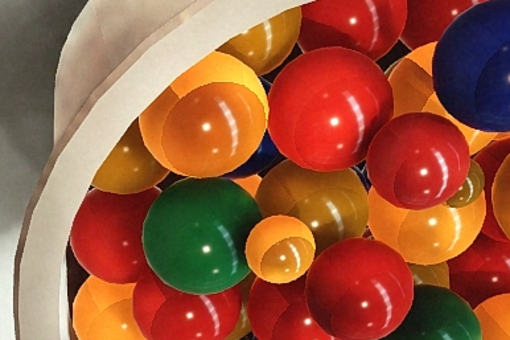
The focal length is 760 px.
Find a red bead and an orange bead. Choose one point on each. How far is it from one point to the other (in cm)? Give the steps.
Red bead: pixel (404, 170), depth ~ 9.9 cm
Orange bead: pixel (282, 242), depth ~ 10.3 cm
Difference across the image ~ 1.8 cm
Depth difference = 10.3 - 9.9 = 0.4 cm
Total distance = sqrt(difference across the image**2 + depth difference**2) = sqrt(1.8**2 + 0.4**2) = 1.8 cm
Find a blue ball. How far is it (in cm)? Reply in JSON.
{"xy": [505, 73], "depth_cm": 9.0}
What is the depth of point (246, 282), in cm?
13.7
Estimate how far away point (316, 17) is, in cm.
11.6
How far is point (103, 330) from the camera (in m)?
0.131
